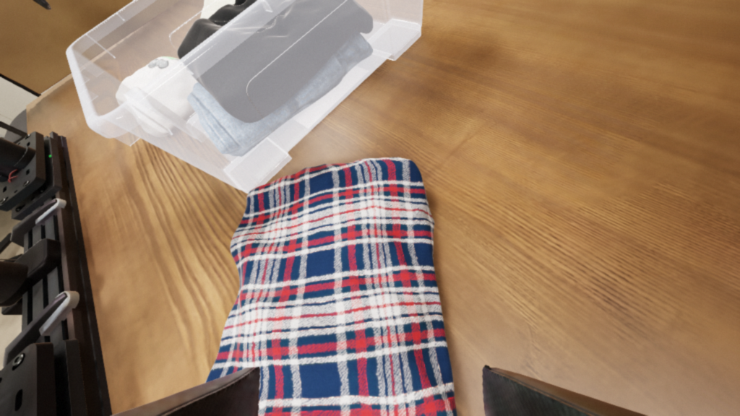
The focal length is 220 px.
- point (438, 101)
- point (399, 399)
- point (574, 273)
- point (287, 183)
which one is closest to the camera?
point (399, 399)

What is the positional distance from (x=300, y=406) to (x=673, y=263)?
26.2 centimetres

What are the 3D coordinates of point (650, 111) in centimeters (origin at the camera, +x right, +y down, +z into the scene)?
(25.2, -8.7, 19.7)

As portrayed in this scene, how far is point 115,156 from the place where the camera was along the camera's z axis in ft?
1.316

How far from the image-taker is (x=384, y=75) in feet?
1.018

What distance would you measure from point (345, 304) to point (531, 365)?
0.427ft

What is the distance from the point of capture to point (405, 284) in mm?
157

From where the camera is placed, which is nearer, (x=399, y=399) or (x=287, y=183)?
(x=399, y=399)

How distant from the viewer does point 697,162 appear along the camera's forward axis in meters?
0.171

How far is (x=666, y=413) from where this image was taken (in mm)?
123

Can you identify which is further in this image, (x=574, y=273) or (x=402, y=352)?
(x=574, y=273)

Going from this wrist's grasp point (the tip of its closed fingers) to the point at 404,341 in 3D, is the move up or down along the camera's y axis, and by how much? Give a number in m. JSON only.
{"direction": "down", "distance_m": 0.031}

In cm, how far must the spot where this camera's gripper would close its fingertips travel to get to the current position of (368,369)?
7.8

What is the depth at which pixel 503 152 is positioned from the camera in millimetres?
216

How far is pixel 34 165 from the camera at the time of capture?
0.359 m

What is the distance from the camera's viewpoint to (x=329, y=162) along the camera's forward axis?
26.6 centimetres

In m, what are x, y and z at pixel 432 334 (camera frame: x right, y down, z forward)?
(0.042, 0.085, 0.148)

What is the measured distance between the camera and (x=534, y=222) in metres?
0.182

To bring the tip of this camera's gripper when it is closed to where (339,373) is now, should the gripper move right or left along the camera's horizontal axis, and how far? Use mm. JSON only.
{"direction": "left", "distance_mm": 19}

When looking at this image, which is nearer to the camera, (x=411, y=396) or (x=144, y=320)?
(x=411, y=396)

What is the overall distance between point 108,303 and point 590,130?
546 mm

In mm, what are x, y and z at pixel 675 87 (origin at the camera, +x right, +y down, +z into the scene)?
(280, -110, 201)

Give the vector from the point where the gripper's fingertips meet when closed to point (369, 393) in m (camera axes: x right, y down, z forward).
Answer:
(-0.001, 0.054, 0.063)

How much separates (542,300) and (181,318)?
1.077 feet

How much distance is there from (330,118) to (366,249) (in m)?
0.212

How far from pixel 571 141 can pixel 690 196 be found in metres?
0.084

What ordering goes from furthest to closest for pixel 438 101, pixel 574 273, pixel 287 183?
1. pixel 438 101
2. pixel 287 183
3. pixel 574 273
